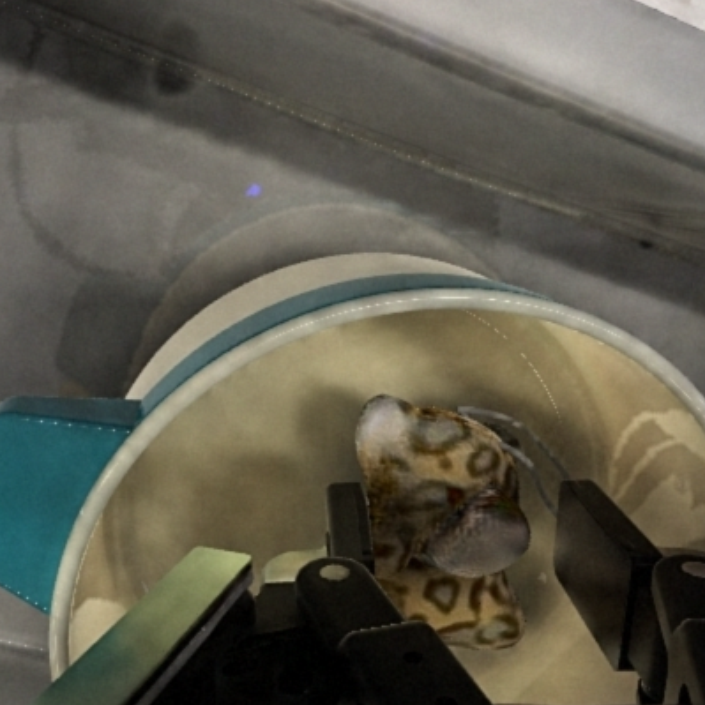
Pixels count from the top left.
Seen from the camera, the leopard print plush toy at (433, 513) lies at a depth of 6.5 inches.
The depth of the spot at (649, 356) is 5.1 inches.
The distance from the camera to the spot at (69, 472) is 4.7 inches.
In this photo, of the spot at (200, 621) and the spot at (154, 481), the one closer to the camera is the spot at (200, 621).
